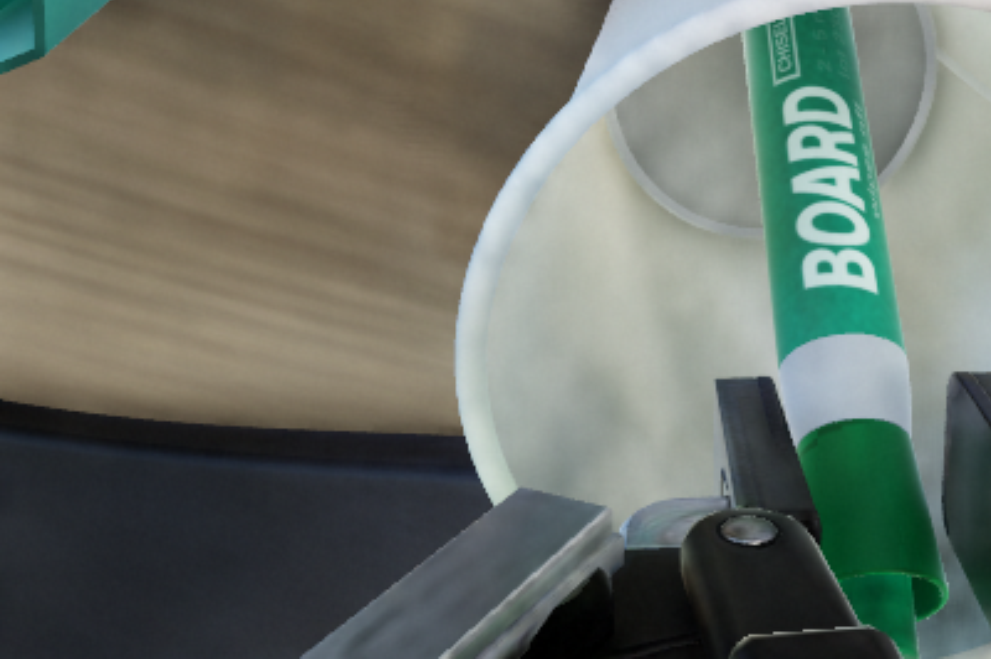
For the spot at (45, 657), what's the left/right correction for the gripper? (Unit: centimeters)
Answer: 13.8 cm to the left.
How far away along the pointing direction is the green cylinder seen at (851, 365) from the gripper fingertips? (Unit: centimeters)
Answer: ~1.1 cm.
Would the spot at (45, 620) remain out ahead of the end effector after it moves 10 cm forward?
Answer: No.
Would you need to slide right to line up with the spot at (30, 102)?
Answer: No.
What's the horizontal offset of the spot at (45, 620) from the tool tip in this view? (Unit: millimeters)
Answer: 137 mm to the left.
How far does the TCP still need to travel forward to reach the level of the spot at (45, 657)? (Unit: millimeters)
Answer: ~83 mm.
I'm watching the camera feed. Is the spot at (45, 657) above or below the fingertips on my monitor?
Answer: Below.
